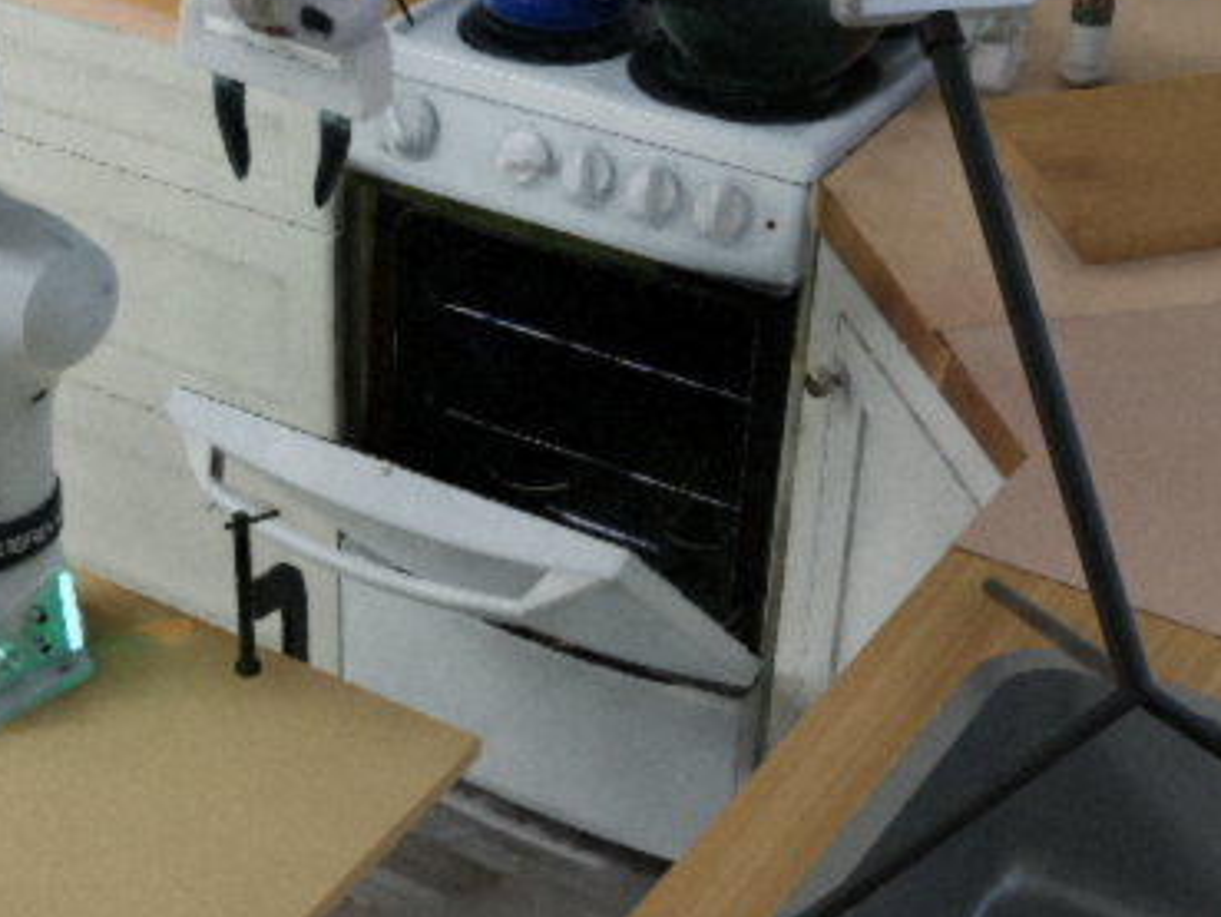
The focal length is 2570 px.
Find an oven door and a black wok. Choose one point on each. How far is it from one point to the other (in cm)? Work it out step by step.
Oven door: at (392, 514), depth ≈ 235.4 cm
Black wok: at (752, 8), depth ≈ 252.2 cm
Difference in the image plane ≈ 61.4 cm
Depth difference = 252.2 − 235.4 = 16.8 cm
Total distance = √(difference in the image plane² + depth difference²) = √(61.4² + 16.8²) = 63.7 cm
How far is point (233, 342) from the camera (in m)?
2.843
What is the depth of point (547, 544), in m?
2.279
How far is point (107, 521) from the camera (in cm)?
312.4
